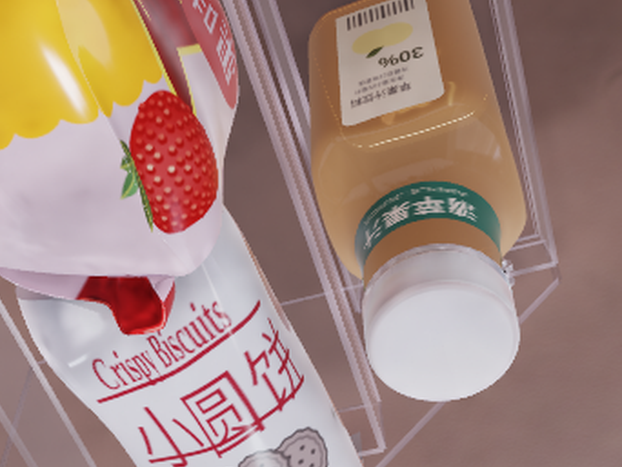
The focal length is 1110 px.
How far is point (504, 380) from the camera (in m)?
0.504
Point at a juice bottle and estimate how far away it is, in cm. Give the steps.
Pixel: (386, 146)
Opposite edges: (311, 166), (499, 113)
Size in the image = sqrt((499 - 311)**2 + (166 - 113)**2) = 195 px
Real size ~ 5.6 cm
Depth = focal length * real size / size in the image = 1110 * 5.6 / 195 = 31.9 cm
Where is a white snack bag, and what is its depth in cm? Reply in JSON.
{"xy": [270, 426], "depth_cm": 28.9}
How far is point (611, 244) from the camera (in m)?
0.458
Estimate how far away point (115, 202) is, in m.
0.229
